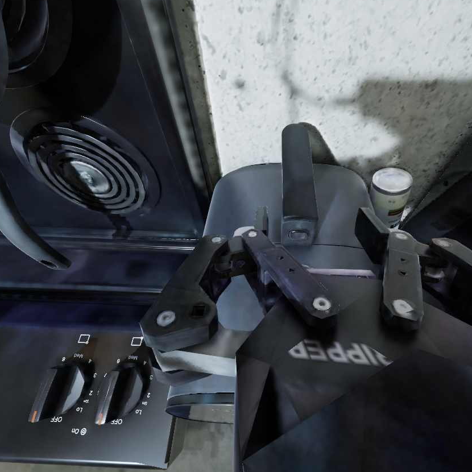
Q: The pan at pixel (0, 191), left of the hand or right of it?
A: Looks like left.
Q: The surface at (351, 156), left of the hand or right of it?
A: Looks like right.
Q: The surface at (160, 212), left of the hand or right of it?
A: Looks like left.
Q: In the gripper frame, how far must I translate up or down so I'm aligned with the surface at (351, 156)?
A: Estimate: 0.7 cm up.
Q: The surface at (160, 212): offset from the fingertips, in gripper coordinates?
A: Move 21.2 cm left, 8.2 cm down and 17.8 cm forward.
